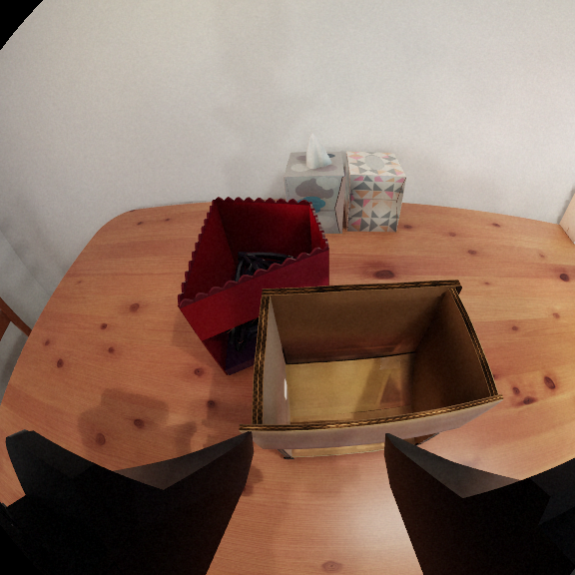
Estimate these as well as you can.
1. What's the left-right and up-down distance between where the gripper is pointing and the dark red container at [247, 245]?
left by 4.5in / up by 5.3in
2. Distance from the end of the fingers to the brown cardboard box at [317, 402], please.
7.7in
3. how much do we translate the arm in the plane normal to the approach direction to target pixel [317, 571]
left by 0.3in / down by 9.0in
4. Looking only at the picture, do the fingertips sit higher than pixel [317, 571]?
yes
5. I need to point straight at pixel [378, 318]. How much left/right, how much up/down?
right by 1.8in / up by 1.6in
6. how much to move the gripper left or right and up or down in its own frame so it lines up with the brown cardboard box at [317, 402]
left by 0.3in / down by 2.1in
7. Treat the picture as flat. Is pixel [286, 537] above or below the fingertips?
below
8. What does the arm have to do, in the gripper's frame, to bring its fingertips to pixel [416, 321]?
right by 3.2in / up by 1.5in / forward by 5.5in
